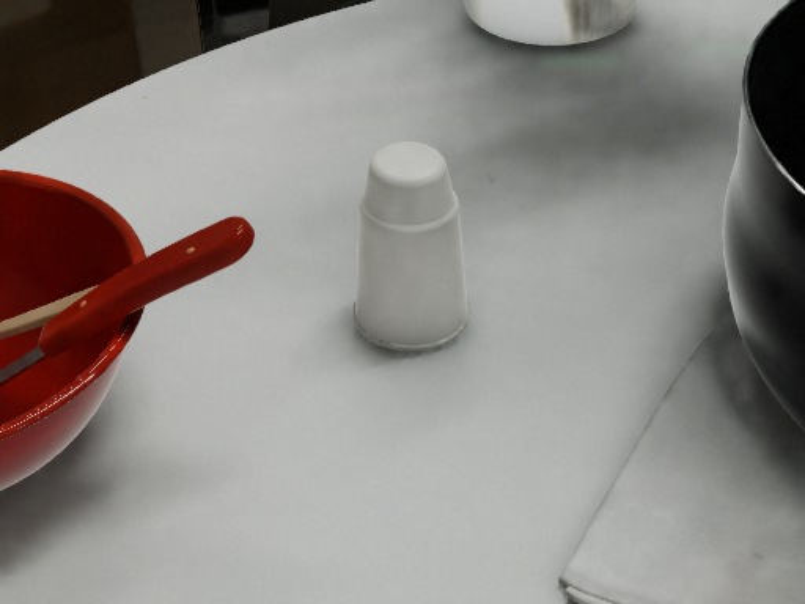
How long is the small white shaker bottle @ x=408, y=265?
Looks like 0.078 m.
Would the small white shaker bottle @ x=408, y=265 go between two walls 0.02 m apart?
No
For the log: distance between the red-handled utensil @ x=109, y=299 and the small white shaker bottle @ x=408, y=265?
Best guess: 0.112 m.
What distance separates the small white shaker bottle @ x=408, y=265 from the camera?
That's 0.528 m.
